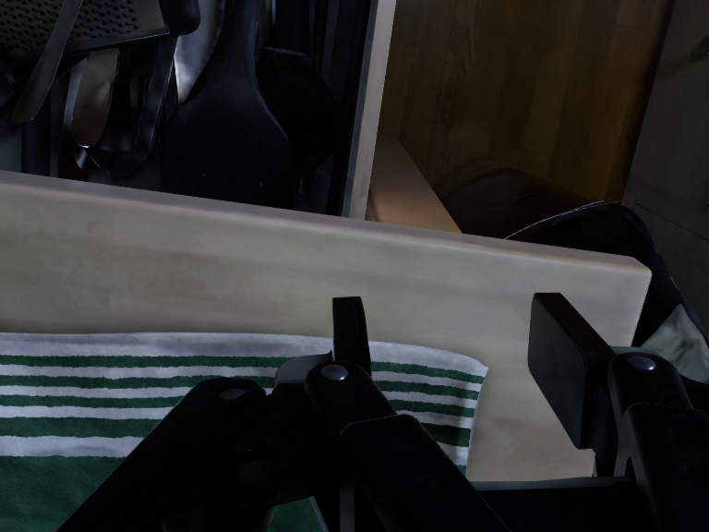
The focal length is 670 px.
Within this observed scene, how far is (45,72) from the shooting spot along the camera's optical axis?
1.278 ft

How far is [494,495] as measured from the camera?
0.10 meters

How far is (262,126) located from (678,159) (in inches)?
34.76

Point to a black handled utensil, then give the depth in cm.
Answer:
(317, 28), 45.8 cm

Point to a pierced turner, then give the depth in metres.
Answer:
[237,101], 0.421 metres

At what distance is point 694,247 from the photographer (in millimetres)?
1006

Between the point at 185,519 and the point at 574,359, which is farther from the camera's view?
the point at 574,359

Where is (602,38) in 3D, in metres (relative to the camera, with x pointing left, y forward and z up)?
(-0.436, 1.182, 0.400)

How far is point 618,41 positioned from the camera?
1.18 metres

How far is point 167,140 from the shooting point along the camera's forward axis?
1.428 feet

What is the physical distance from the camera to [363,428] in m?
0.10

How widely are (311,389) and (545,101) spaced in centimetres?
119.4

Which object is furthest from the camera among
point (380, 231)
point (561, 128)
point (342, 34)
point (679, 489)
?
point (561, 128)

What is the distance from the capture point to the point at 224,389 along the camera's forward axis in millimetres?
117

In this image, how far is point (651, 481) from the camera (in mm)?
87

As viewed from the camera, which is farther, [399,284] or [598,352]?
[399,284]

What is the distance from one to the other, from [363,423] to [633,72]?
1.26 m

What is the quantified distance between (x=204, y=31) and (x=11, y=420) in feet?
0.87

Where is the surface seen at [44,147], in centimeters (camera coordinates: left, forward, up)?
(22.4, 48.6, 8.6)
